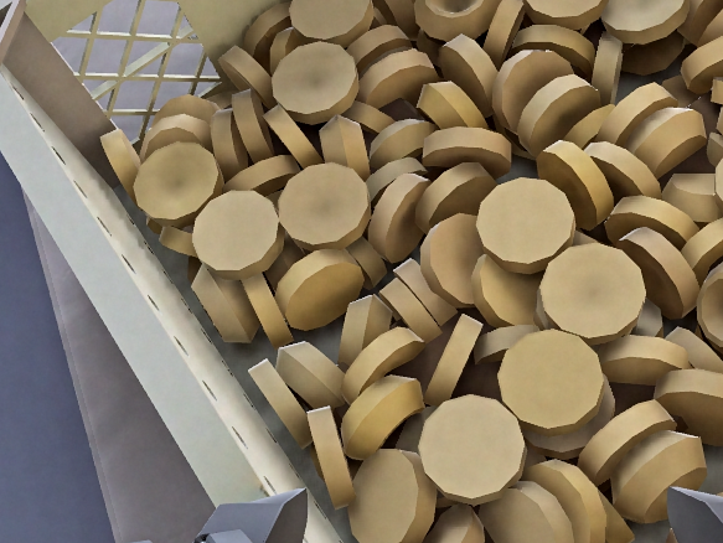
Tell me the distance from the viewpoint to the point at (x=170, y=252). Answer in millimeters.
492 mm

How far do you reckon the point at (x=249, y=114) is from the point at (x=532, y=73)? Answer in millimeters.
122 mm

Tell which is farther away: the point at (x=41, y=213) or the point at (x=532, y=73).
the point at (x=532, y=73)

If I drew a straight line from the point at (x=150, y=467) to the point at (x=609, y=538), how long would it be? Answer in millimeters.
197 mm

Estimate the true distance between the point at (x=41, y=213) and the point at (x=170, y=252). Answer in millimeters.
139 mm

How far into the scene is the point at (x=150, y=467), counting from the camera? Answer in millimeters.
453 mm

